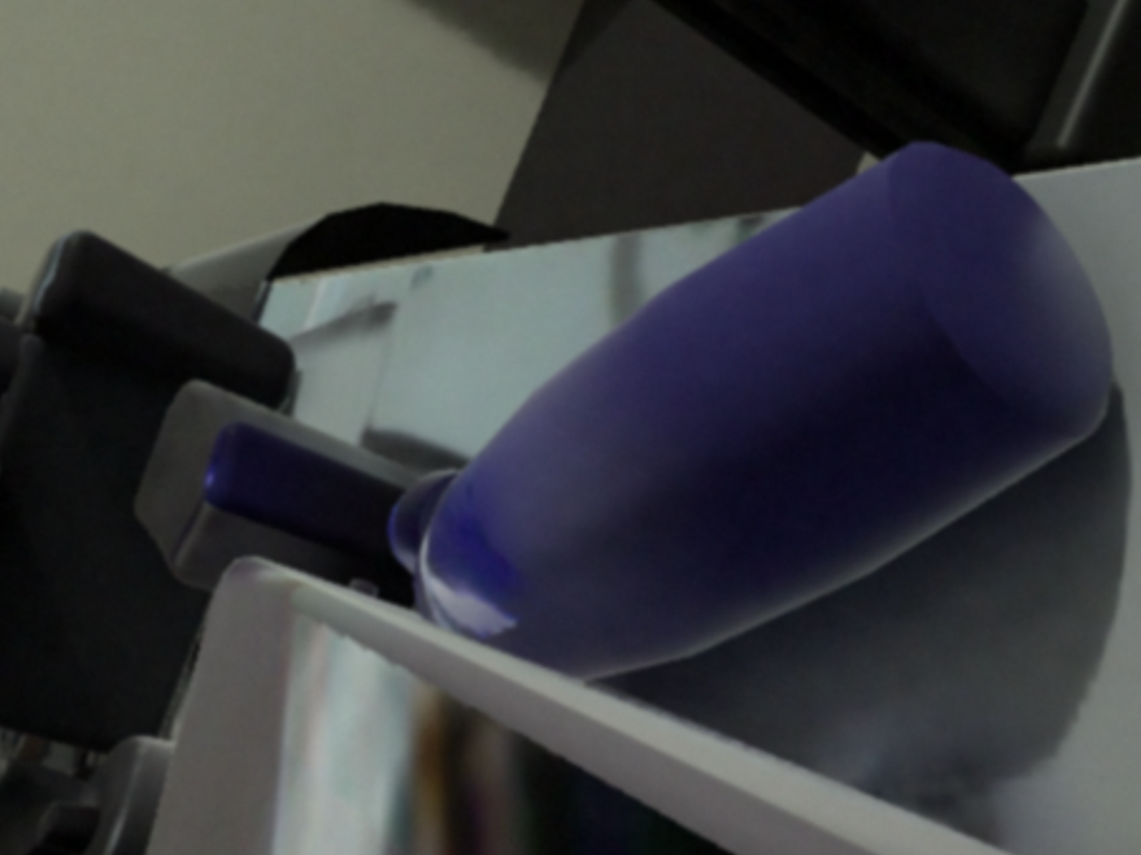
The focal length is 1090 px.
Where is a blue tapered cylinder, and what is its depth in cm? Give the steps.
Position in the image: (679, 476)
Endpoints: (662, 289), (837, 586)
Span in the image = sqrt((837 - 662)^2 + (586 - 289)^2) = 345 px
True span ≈ 2.4 cm
Depth = focal length * true span / span in the image = 1090 * 2.4 / 345 = 7.6 cm
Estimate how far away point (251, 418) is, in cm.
14.7
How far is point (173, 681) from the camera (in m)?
0.236
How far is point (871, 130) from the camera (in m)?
0.742
